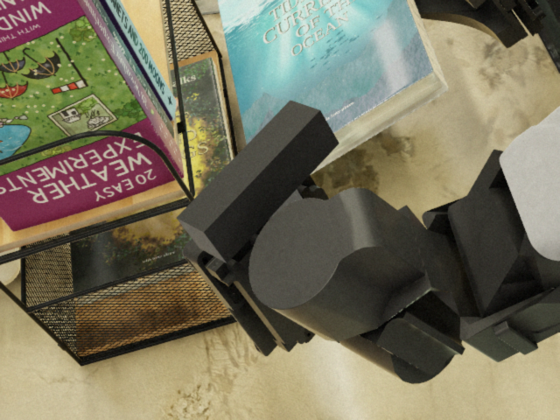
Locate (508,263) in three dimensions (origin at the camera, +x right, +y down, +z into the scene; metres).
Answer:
(0.108, 0.025, 0.500)

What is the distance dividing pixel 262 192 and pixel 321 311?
0.081 m

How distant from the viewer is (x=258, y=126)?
0.786 m

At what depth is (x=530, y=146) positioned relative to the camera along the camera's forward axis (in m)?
0.494

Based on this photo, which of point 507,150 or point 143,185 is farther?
point 143,185

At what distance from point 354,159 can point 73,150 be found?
0.297 m

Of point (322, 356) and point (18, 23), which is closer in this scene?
point (18, 23)

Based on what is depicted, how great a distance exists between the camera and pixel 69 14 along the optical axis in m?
0.595

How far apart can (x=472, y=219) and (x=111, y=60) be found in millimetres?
237

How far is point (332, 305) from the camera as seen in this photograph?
0.492 meters

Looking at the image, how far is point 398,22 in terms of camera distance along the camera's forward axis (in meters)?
0.747

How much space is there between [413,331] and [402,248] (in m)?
0.054

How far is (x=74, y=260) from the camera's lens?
0.889 metres

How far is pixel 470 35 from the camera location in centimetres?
94.6

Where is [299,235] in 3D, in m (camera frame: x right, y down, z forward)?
(0.009, 0.012, 0.505)

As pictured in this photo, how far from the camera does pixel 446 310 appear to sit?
545 mm

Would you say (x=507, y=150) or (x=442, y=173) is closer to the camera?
(x=507, y=150)
